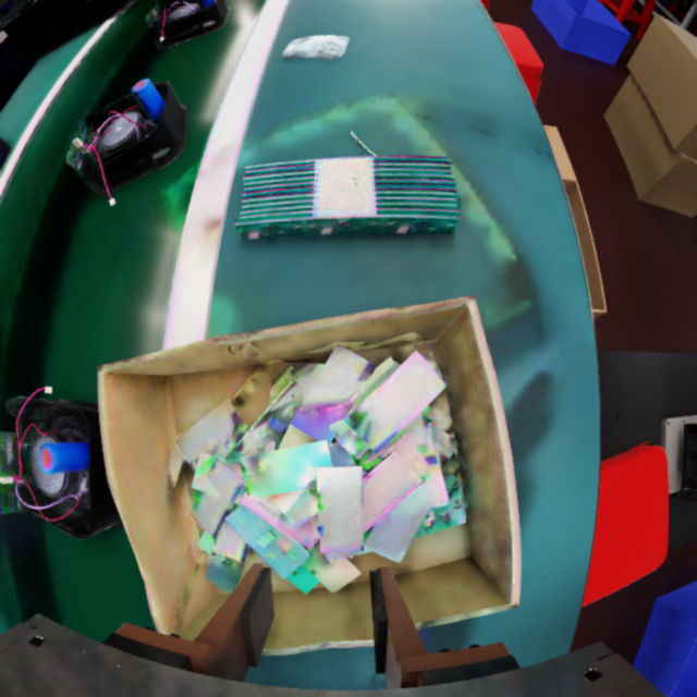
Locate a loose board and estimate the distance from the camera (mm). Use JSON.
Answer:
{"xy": [344, 502], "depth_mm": 199}

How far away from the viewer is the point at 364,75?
314 millimetres

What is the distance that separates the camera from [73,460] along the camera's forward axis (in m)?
0.20

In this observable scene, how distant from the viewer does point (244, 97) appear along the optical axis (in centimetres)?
31.5

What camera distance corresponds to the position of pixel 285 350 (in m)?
0.21

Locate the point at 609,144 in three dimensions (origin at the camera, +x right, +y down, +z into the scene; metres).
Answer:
(1.204, -0.942, 1.139)

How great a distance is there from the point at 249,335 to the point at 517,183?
0.27 m

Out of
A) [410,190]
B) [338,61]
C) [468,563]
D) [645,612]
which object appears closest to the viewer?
[468,563]

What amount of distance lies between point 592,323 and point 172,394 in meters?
0.34

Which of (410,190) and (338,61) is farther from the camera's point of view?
(338,61)

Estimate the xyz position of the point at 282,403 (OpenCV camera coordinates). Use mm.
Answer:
(-40, 33, 211)

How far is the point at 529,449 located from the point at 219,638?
232 mm

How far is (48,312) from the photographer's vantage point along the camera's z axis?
0.935 feet

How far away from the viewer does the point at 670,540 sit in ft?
1.62

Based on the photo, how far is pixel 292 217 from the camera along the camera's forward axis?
259 millimetres

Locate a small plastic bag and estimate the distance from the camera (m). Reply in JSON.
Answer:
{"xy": [333, 45], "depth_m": 0.318}

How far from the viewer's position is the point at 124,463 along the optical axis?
0.576 feet

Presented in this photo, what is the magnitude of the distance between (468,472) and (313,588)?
0.14 meters

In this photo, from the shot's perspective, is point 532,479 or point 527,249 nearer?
point 532,479
